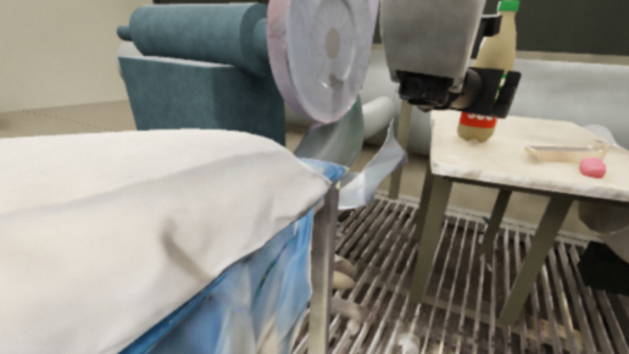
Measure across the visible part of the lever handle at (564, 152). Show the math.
True size ~ 12.3 cm
Endpoints: (529, 154), (608, 150)
Size in pixels = sqrt((608 - 529)**2 + (154 - 150)**2) = 79 px
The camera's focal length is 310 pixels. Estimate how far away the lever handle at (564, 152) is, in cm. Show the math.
Distance = focal length * true size / size in pixels = 310 * 12.3 / 79 = 48.3 cm
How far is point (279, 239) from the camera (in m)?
0.257
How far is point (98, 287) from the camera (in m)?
0.145
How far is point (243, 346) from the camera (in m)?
0.247
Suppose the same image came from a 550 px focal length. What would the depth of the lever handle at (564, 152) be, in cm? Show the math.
Distance = focal length * true size / size in pixels = 550 * 12.3 / 79 = 85.6 cm
